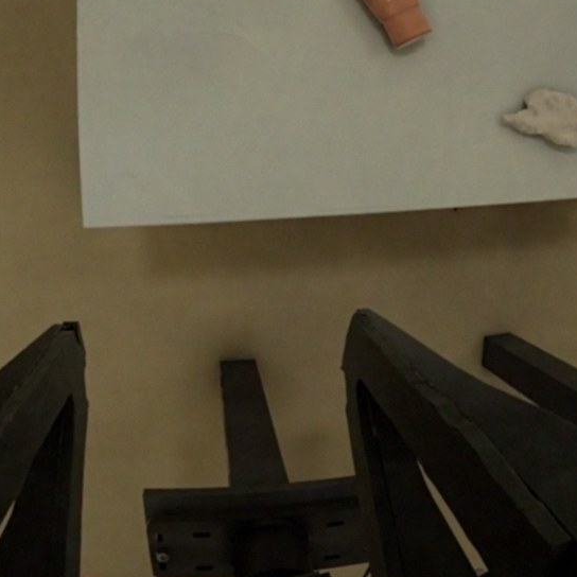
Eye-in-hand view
Distance of the pale lumpy blob at x=559, y=114 from the lens? In centimetres, please. Leave out the unit.
38.6
Find the depth of pixel x=195, y=107. In centimetres, please. Leave out the unit.
35.1
Which is farther away in this picture, pixel x=213, y=561 or pixel x=221, y=10?
pixel x=213, y=561
Is pixel x=354, y=327 or pixel x=278, y=193 the nearer one?
pixel x=354, y=327
depth of pixel x=514, y=28
In centimetres, please. Leave out the unit.
37.8
Guess how far pixel x=223, y=59 is from the lens. In centimetres, please. Leave out the unit.
34.6
